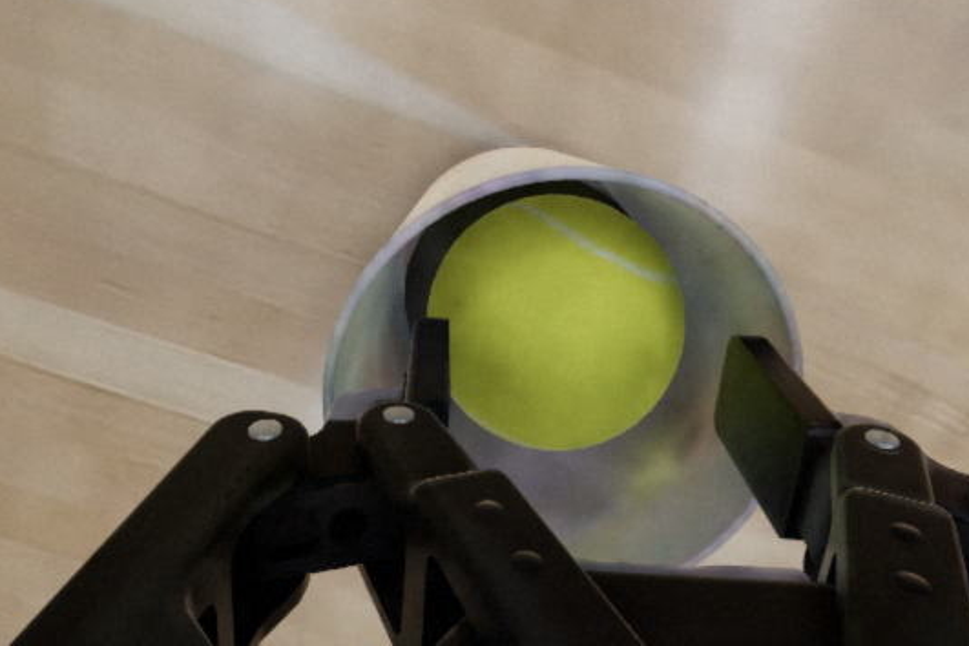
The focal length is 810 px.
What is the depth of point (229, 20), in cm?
25.7
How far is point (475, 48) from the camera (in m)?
0.260
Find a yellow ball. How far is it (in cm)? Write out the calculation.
Location: (568, 376)
Edges: (523, 199), (596, 445)
Size in the image = √((596 - 523)² + (445 - 199)²) = 257 px
Physical size ≈ 6.0 cm
Distance = focal length × physical size / size in the image = 810 × 6.0 / 257 = 18.9 cm
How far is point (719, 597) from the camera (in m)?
0.089
